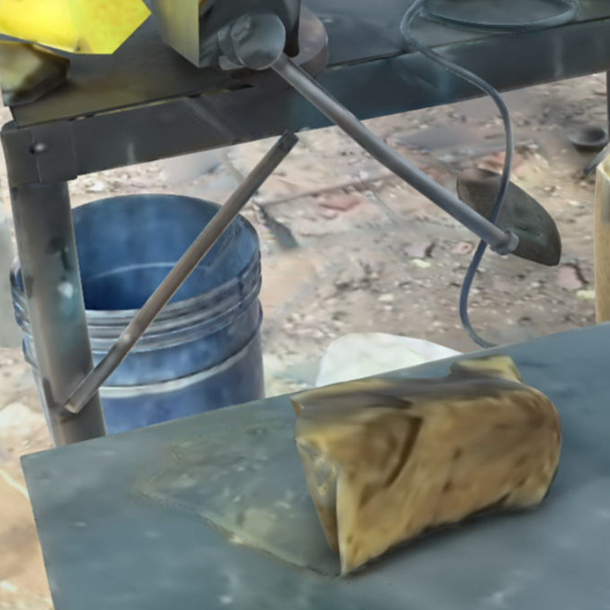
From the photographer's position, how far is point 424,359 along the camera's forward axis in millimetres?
2092

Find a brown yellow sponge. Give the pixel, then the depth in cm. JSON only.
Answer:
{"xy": [401, 446], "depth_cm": 91.7}

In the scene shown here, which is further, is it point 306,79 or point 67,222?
point 67,222

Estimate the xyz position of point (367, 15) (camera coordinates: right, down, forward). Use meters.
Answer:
(0.054, -0.249, 1.646)

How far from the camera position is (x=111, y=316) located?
6.878ft

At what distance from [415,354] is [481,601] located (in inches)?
47.46

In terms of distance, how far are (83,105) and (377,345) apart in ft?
2.275

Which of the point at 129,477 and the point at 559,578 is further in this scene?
the point at 129,477

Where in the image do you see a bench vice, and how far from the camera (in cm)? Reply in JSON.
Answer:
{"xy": [198, 9], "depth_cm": 139.7}

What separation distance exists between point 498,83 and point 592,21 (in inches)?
3.74

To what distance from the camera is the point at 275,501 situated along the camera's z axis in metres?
0.997

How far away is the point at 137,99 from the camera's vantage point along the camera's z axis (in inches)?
60.30

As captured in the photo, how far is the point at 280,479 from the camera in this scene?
3.326 feet

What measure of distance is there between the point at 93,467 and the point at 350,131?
50.1 centimetres

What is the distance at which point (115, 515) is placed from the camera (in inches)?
39.36

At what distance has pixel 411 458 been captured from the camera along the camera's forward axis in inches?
36.21

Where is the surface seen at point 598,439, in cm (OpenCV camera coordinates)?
(15.6, 7.1, 101.8)

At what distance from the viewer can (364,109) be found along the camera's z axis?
5.285 ft

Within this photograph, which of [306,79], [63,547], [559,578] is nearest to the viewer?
[559,578]
